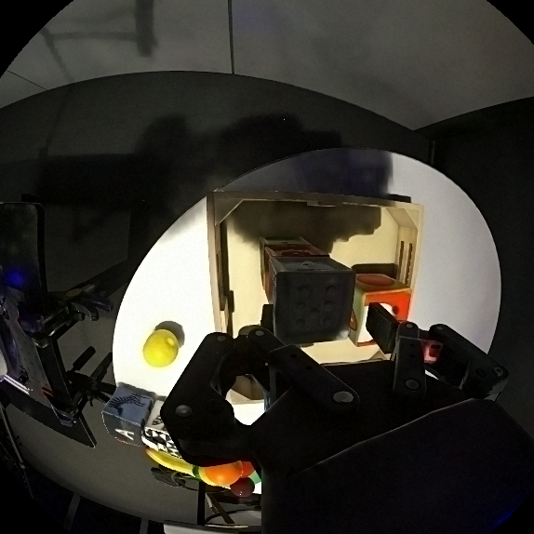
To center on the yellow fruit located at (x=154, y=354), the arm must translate left.
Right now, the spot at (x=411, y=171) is 30.0 cm from the gripper tips.
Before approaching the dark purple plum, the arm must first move 10.5 cm left and 42.2 cm down.
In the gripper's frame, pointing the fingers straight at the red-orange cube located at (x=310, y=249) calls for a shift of 0.4 cm right and 3.1 cm up.
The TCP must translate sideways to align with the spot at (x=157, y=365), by 19.8 cm left.
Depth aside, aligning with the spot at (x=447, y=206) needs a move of 28.0 cm right and 9.7 cm up.
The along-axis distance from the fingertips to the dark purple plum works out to 5.1 cm.
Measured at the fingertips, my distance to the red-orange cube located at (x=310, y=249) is 9.2 cm.
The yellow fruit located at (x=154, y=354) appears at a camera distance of 26.9 cm.
